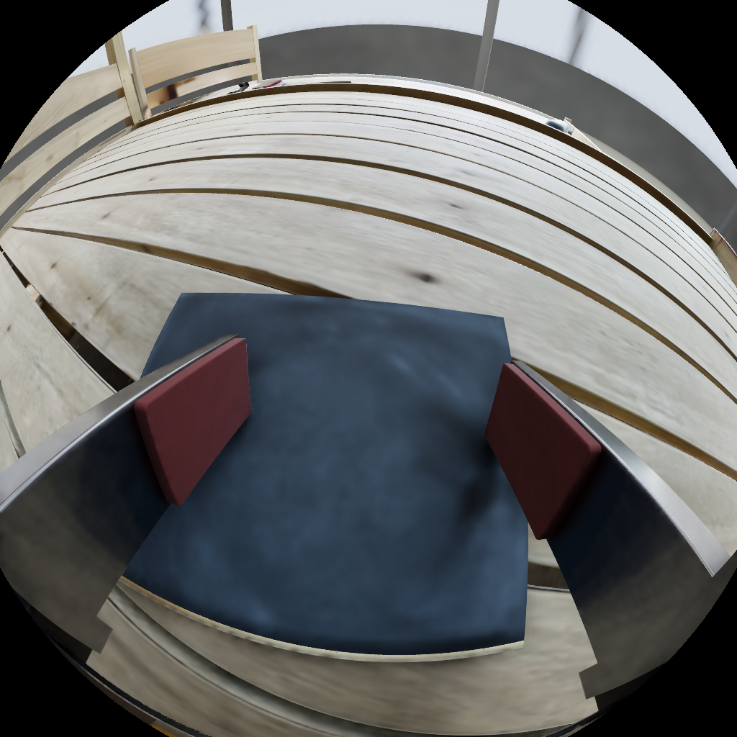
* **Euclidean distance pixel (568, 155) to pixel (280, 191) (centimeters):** 47
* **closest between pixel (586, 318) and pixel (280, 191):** pixel (586, 318)
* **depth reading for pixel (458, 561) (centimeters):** 6
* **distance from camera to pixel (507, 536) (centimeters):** 7
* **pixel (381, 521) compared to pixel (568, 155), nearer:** pixel (381, 521)
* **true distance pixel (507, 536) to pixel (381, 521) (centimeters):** 4
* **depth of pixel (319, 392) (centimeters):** 9
